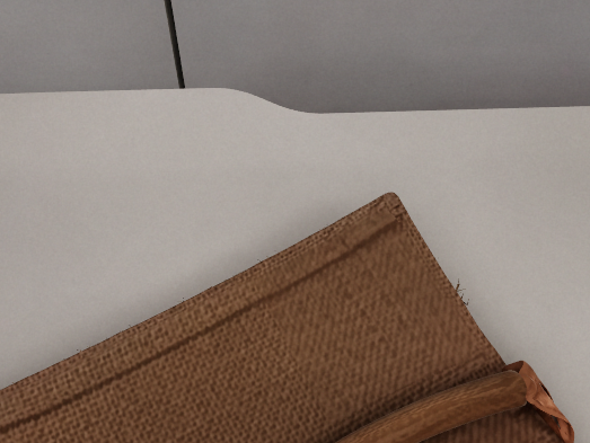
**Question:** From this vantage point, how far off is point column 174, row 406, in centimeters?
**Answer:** Point column 174, row 406 sits about 18.3 cm away.

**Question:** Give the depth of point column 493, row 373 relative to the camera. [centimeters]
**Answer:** Around 20.2 cm.

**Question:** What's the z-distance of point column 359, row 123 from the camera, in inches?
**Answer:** Maybe 12.3 in.

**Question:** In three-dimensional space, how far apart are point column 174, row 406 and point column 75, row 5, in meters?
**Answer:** About 0.216 m, straight-line.

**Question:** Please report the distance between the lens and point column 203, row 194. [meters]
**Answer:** 0.276 m or so.

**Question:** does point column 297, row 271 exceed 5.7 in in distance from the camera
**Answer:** yes

